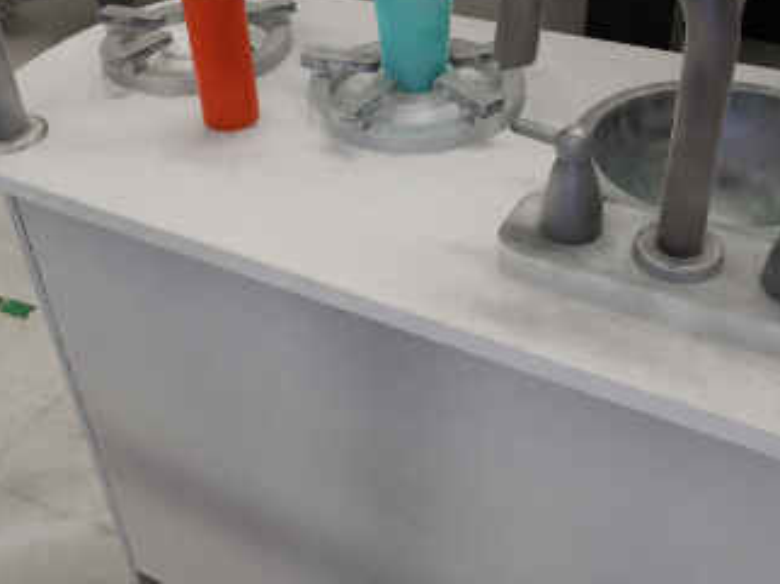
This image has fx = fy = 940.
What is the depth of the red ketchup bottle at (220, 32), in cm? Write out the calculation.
Real size: about 3.4 cm
Endpoints: (189, 38), (249, 28)
Size in pixels = sqrt((249 - 189)^2 + (38 - 28)^2) = 61 px
Distance from the camera = focal length * real size / size in pixels = 940 * 3.4 / 61 = 52.4 cm
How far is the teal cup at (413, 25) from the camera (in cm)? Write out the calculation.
Real size: about 4.1 cm
Endpoints: (377, 25), (449, 25)
Size in pixels = 449 - 377 = 72 px
Distance from the camera = focal length * real size / size in pixels = 940 * 4.1 / 72 = 53.5 cm
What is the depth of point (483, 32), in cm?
64.8
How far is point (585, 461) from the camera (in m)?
0.42
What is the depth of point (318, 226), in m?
0.47
